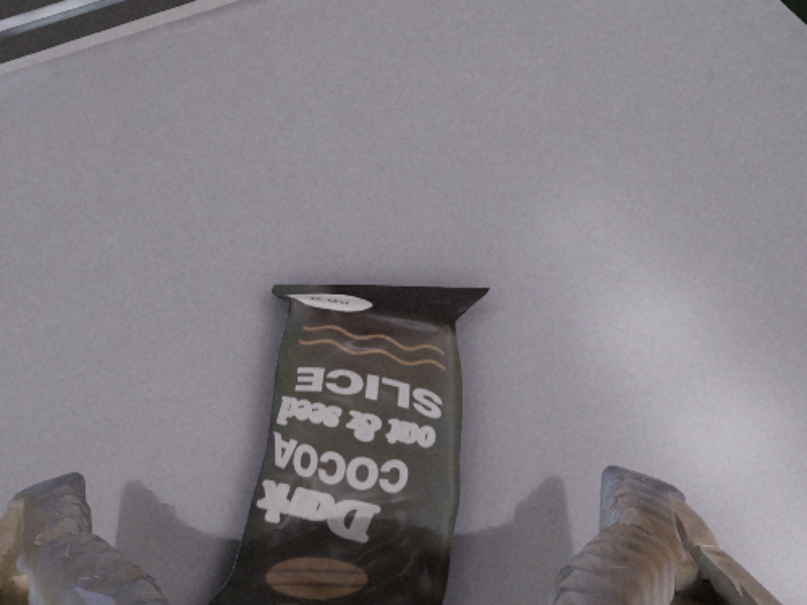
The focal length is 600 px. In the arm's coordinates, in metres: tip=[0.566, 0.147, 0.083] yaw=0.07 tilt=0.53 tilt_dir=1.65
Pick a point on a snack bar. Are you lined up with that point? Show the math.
Snack bar: at (343, 447)
Spot straight below the gripper: (338, 501)
Offset right in the image ≈ 0.001 m
Offset up in the image ≈ 0.016 m
Image right, in the arm's axes = (cos(yaw), sin(yaw)) = (cos(0.07), sin(0.07)) = (0.998, 0.070)
Image up, in the arm's axes = (-sin(yaw), cos(yaw)) = (-0.070, 0.998)
Move = offset right × image right + offset up × image up = 0.001 × (0.998, 0.070) + 0.016 × (-0.070, 0.998) = (0.000, 0.016) m
Goal = tip + move = (0.566, 0.147) + (0.000, 0.016) = (0.566, 0.163) m
Length of the move = √(0.000² + 0.016²) = 0.016 m
Lined up (within 0.02 m)? 0.016 < 0.02, so yes
